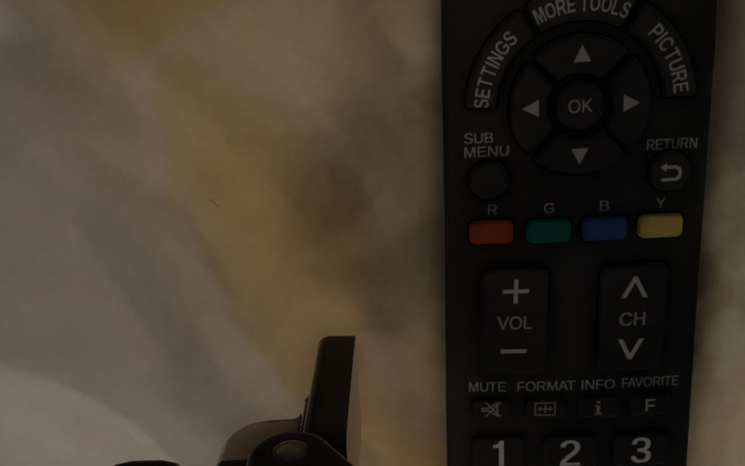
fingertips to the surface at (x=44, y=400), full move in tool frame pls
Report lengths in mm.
114 millimetres to the left, 23 millimetres down, 22 millimetres forward
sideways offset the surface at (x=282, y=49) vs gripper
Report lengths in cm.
5.4 centimetres to the left
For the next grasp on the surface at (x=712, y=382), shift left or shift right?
right
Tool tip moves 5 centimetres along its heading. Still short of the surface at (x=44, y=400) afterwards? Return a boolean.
false
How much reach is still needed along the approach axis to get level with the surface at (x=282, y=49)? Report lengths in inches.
around 0.6 inches
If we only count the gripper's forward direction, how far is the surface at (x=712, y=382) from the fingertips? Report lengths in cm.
around 1.1 centimetres
